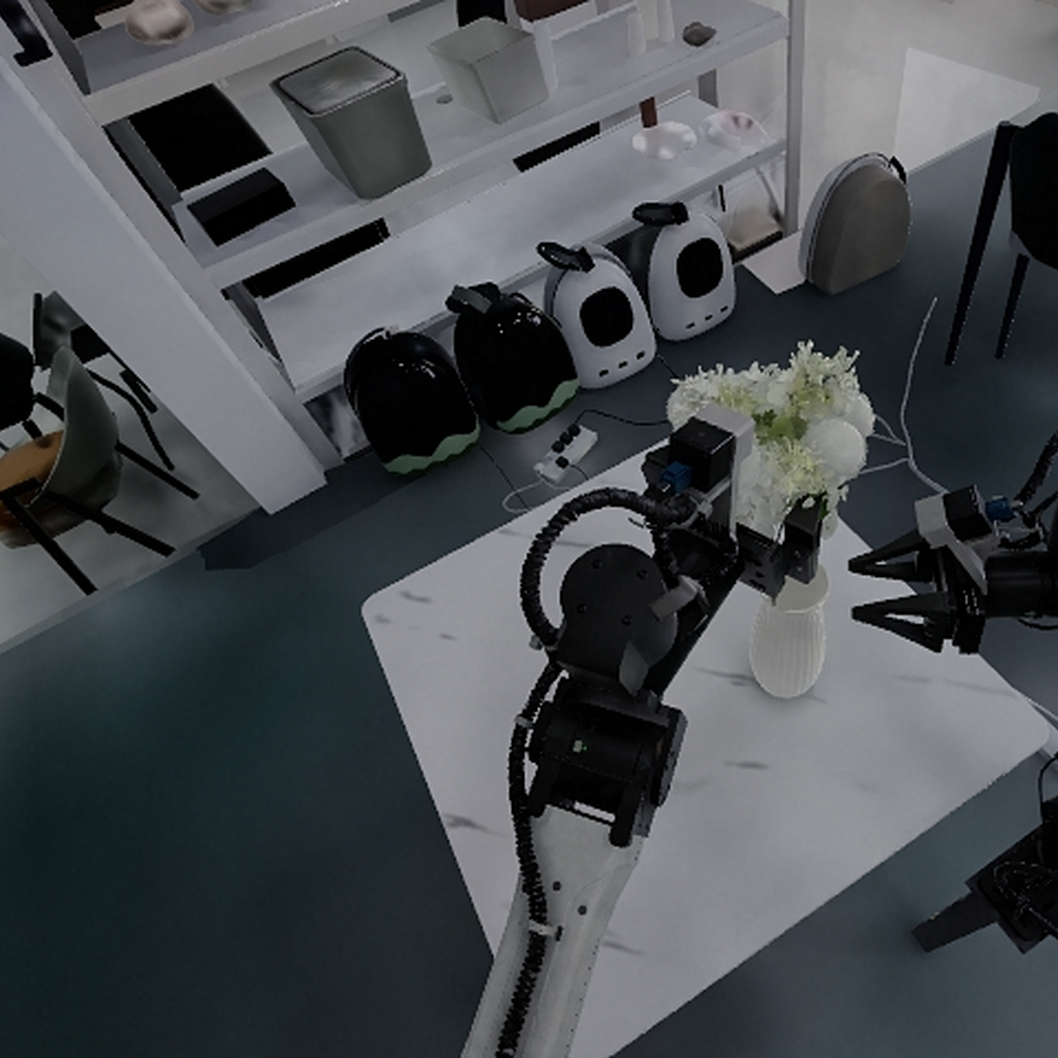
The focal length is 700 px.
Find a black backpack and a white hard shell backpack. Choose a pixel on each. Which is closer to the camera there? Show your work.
Black backpack: pixel (393, 380), depth ≈ 208.4 cm
White hard shell backpack: pixel (616, 347), depth ≈ 234.5 cm
Compare the depths: 208.4 < 234.5
Closer: black backpack
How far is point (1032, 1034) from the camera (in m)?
1.26
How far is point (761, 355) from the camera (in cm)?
242.0
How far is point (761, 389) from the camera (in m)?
0.48
